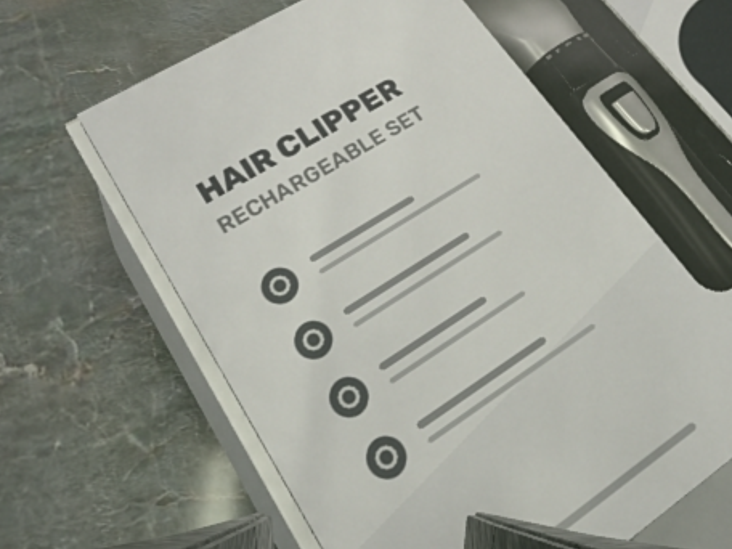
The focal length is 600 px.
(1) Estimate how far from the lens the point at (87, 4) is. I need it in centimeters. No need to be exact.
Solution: approx. 28 centimeters
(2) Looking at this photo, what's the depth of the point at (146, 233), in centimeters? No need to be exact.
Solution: approx. 19 centimeters
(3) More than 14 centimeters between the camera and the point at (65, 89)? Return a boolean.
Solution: true
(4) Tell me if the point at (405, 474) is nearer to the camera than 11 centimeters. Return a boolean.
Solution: false
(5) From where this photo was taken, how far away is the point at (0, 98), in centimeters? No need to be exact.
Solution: approx. 27 centimeters
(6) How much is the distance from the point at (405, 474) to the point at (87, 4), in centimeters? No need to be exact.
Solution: approx. 26 centimeters
